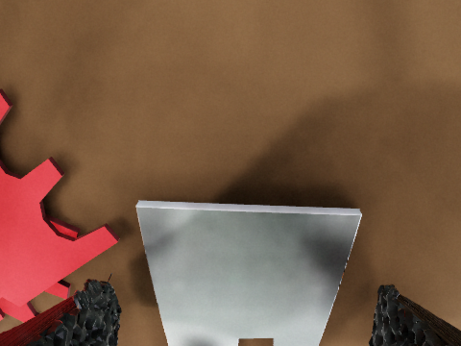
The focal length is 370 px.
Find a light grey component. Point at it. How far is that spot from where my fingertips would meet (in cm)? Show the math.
Where the fingertips would meet: at (244, 306), depth ≈ 9.7 cm
Light grey component: at (237, 253), depth ≈ 9.3 cm
Forward = object depth − fingertip depth = 9.3 − 9.7 = -0.4 cm
Right of the fingertips ≈ -0.2 cm
Down from the fingertips ≈ -1.5 cm
Total distance = √(forward² + right² + down²) = √((-0.4)² + (-0.2)² + (-1.5)²) = 1.6 cm
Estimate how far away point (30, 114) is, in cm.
7.9
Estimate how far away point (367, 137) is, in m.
0.08
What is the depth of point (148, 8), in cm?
7.0
